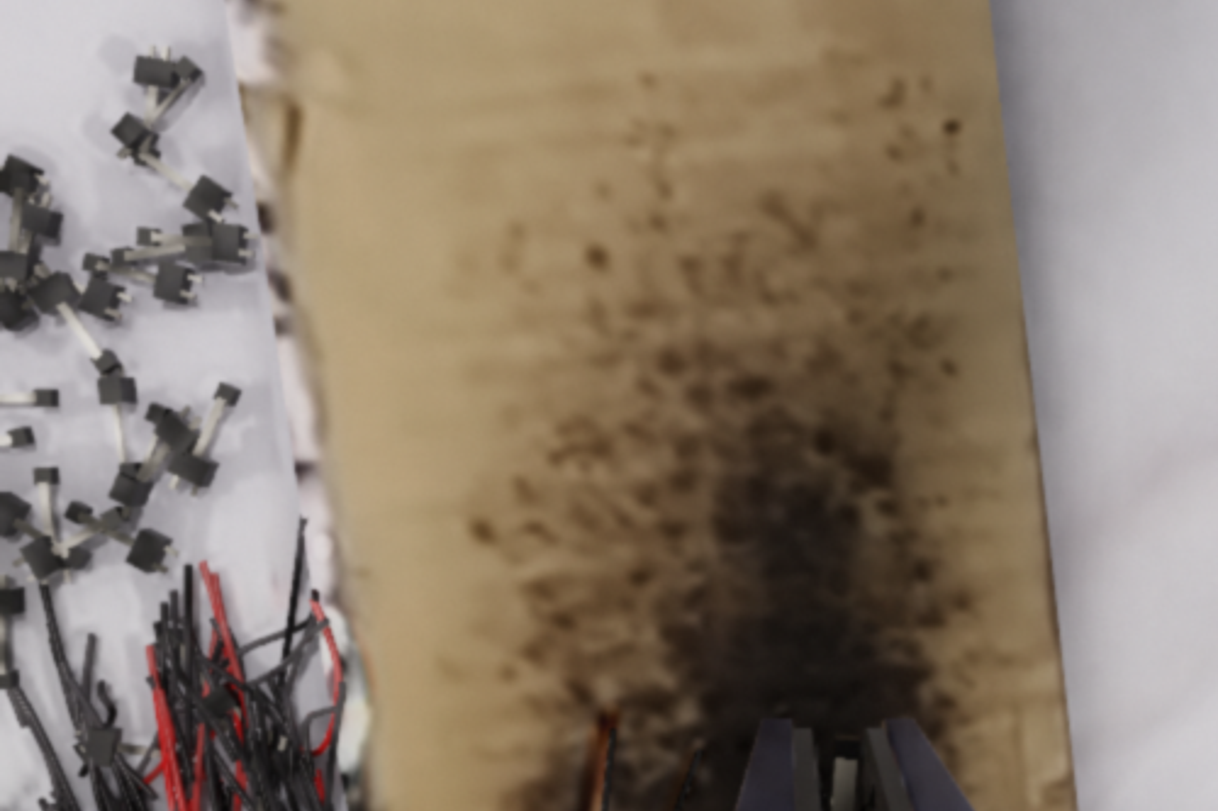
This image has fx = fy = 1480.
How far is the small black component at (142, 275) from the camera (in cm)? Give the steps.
True size ≈ 1.7 cm
Opposite edges: (83, 260), (189, 287)
Size in the image = √((189 − 83)² + (287 − 260)²) = 109 px
Depth = focal length × true size / size in the image = 1480 × 1.7 / 109 = 23.1 cm
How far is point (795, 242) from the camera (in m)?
0.223
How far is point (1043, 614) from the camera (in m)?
0.227
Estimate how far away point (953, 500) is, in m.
0.225
